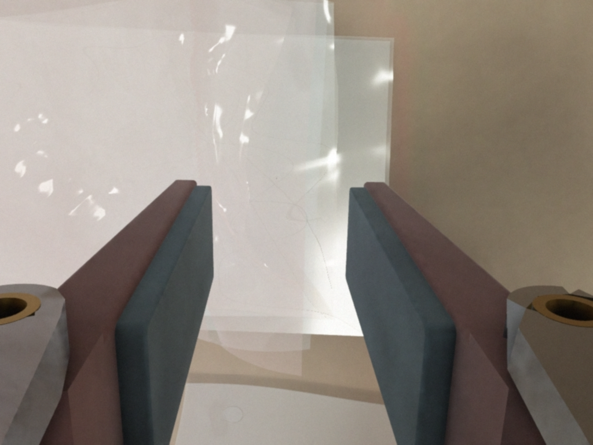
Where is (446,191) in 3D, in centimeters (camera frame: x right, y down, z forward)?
(4.6, -1.0, 17.6)

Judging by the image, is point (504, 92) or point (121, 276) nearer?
point (121, 276)

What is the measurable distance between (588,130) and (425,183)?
1.90 inches

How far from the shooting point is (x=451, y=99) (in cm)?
16.8

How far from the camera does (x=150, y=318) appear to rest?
56 mm

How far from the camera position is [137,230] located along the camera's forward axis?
0.079m

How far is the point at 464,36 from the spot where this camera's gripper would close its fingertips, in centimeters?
9.1

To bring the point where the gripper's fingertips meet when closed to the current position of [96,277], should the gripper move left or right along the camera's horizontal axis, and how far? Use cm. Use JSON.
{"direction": "left", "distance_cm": 1.9}

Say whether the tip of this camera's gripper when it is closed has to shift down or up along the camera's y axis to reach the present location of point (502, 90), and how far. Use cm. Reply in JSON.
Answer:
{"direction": "up", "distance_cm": 4.1}

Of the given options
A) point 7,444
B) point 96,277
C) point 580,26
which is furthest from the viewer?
point 580,26

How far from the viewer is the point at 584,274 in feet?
0.577

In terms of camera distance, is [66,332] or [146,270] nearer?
[66,332]

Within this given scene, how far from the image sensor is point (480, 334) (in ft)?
0.168

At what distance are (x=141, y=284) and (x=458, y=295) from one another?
0.035 m

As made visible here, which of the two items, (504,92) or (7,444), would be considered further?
(504,92)

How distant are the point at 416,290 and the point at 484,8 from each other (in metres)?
0.124

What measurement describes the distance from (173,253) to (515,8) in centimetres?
13.1

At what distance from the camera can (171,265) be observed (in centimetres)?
6.9

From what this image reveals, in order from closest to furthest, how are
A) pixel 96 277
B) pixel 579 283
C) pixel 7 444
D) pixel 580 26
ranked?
1. pixel 7 444
2. pixel 96 277
3. pixel 580 26
4. pixel 579 283

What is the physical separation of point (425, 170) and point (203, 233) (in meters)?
0.097

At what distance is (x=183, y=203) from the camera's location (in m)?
0.095

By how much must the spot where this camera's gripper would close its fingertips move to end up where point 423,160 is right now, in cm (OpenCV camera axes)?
(4.2, -2.1, 6.2)

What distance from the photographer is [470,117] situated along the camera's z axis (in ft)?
0.552

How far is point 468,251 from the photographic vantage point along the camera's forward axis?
0.180 m

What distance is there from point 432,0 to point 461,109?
0.105ft

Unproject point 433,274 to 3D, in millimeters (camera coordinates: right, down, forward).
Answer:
(16, 6, 66)

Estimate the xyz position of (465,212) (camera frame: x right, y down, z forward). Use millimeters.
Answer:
(53, -3, 177)
